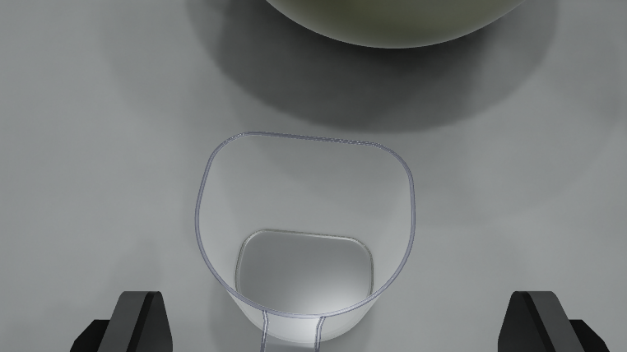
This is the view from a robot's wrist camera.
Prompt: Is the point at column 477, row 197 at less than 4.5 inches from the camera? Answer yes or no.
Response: no

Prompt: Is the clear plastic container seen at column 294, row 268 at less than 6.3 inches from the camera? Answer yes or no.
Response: no

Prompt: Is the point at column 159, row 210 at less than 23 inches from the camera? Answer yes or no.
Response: yes

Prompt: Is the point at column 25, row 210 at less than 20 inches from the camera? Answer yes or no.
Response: yes

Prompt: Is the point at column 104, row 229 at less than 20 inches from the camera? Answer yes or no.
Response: yes

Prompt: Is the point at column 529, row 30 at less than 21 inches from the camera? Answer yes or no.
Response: yes

